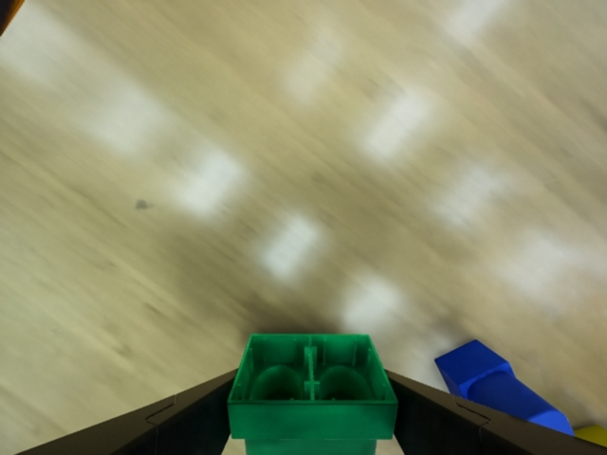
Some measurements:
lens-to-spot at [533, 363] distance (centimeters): 12
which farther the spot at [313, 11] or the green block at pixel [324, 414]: spot at [313, 11]
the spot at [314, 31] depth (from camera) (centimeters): 11
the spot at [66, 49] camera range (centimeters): 11
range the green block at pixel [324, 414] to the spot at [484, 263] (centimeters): 13
